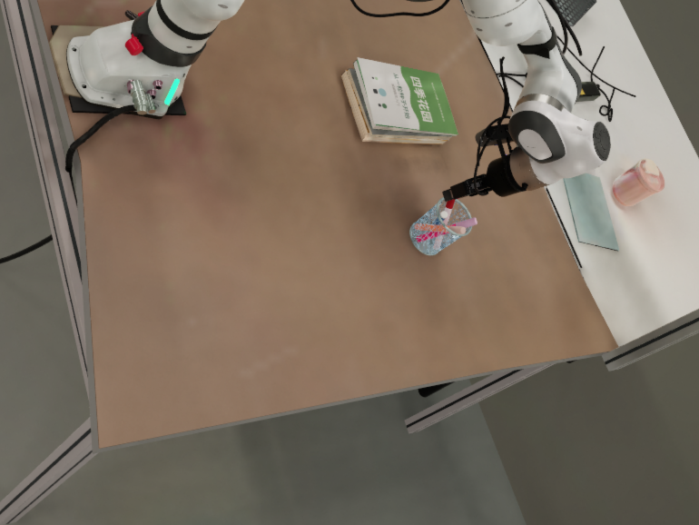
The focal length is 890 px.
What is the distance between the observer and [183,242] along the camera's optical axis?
1564 millimetres

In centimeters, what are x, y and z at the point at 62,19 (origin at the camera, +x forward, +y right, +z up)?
(163.1, -53.4, 45.1)

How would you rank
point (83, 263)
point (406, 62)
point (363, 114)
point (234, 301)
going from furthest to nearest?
point (406, 62), point (363, 114), point (234, 301), point (83, 263)

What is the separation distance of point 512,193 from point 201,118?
2.016 feet

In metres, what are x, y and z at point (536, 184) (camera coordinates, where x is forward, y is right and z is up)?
(1.652, 0.344, 0.143)

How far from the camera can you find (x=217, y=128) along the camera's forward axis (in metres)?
1.721

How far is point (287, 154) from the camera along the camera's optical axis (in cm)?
179.1

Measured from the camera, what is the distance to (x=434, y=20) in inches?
89.68

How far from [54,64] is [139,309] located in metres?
0.488

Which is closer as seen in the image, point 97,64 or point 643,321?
point 97,64

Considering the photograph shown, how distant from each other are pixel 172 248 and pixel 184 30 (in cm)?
37.4

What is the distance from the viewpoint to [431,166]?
79.41 inches

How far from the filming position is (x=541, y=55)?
1.547 meters

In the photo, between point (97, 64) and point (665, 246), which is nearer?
point (97, 64)

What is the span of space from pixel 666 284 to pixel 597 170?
345mm

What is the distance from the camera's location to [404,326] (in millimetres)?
1759

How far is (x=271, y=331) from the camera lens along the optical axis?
1.583m
